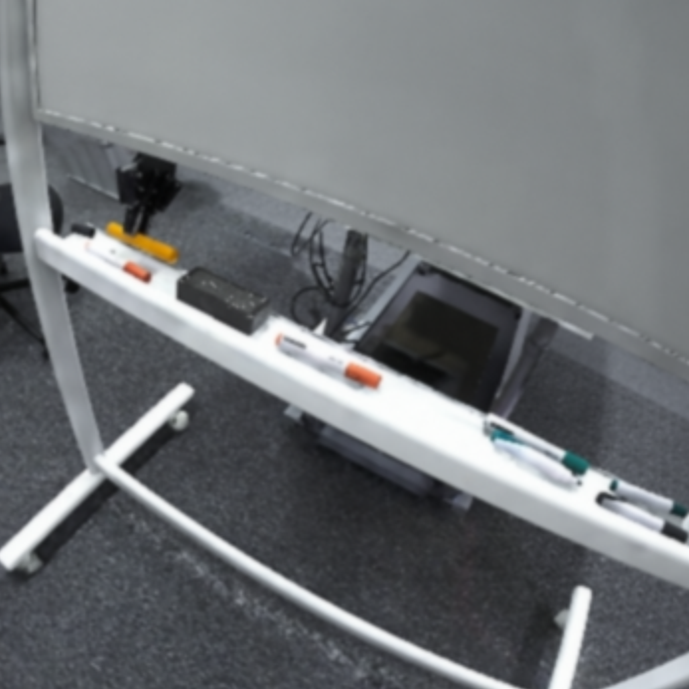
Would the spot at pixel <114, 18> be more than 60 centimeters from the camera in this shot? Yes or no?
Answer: No
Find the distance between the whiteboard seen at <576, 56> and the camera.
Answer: ~26.0 centimeters
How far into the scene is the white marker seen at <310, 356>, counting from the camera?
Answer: ~57.7 centimeters
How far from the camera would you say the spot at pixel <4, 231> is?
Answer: ~119.3 centimeters
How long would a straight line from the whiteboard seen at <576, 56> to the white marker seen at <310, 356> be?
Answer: ~42.5 centimeters
